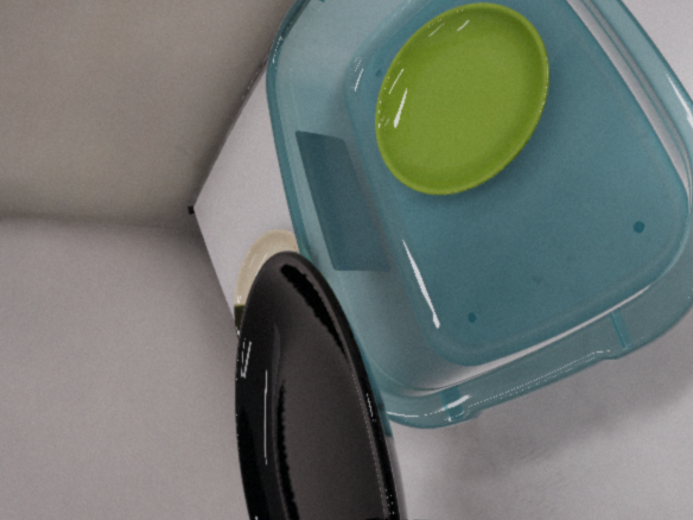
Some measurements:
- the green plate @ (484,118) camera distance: 0.323 meters
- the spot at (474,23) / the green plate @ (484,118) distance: 0.081 meters
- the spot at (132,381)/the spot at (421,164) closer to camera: the spot at (421,164)
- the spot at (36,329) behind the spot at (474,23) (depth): 0.133 meters
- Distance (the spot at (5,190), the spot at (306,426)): 0.573 meters
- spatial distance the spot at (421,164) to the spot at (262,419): 0.226 meters
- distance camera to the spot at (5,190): 0.522 meters
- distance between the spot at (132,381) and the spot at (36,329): 0.125 meters
